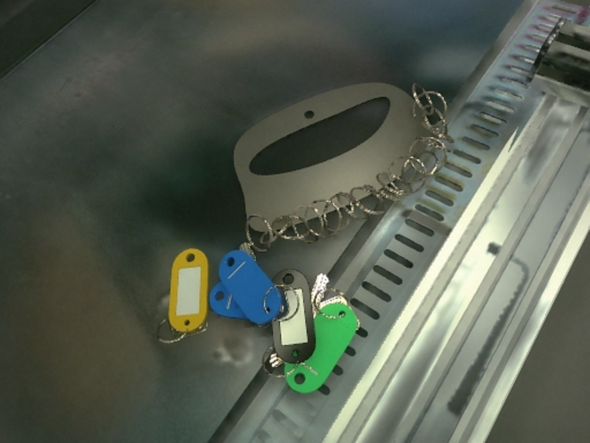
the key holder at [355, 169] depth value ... 26 centimeters
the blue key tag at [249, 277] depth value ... 23 centimeters
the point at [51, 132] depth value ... 31 centimeters
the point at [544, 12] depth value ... 31 centimeters
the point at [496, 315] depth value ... 22 centimeters
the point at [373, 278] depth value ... 23 centimeters
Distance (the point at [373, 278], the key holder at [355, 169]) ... 7 centimeters
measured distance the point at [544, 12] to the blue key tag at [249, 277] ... 29 centimeters
